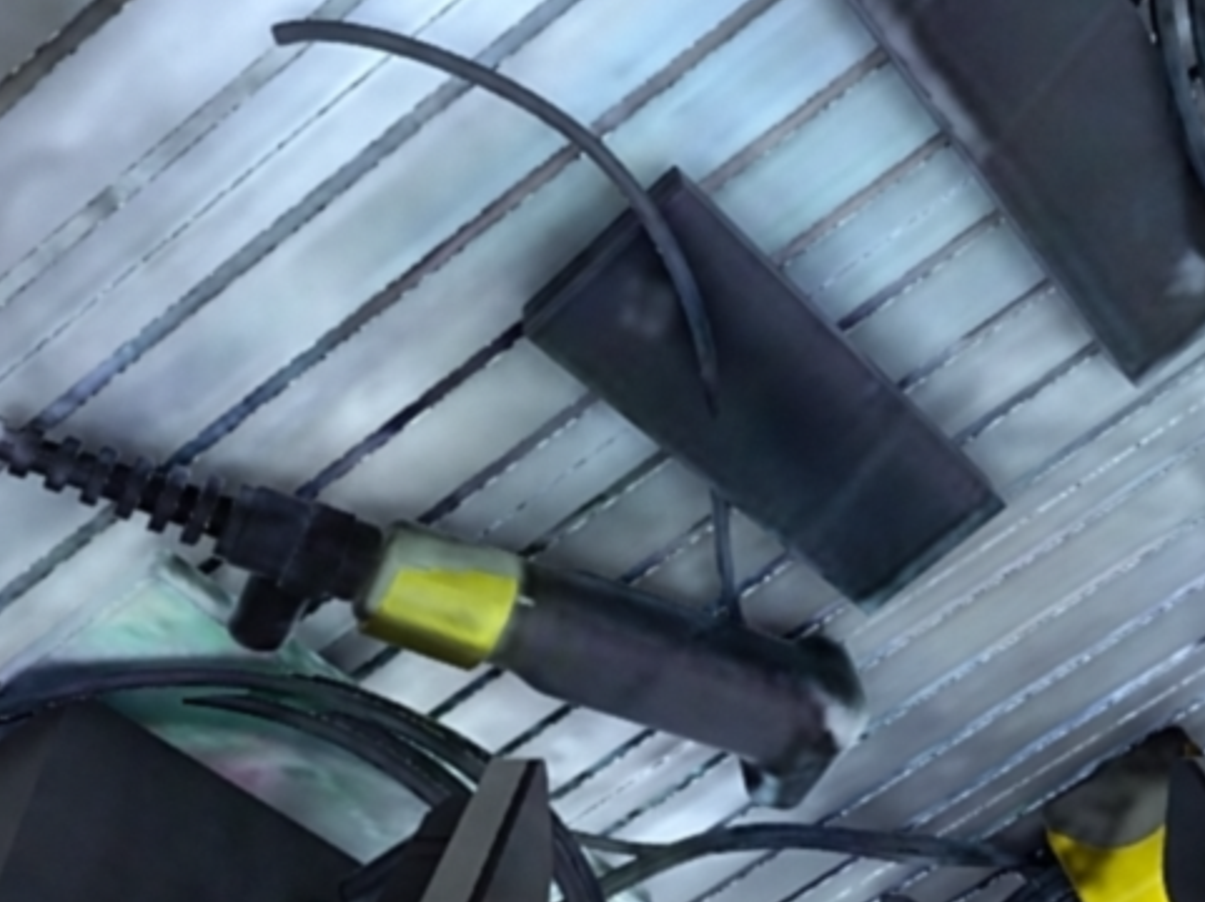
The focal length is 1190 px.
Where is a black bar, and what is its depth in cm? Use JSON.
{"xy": [802, 387], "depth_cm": 34.2}
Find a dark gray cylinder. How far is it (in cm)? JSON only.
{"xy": [705, 652], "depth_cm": 37.3}
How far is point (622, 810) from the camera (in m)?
0.450
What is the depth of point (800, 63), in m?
0.311
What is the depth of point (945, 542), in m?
0.386
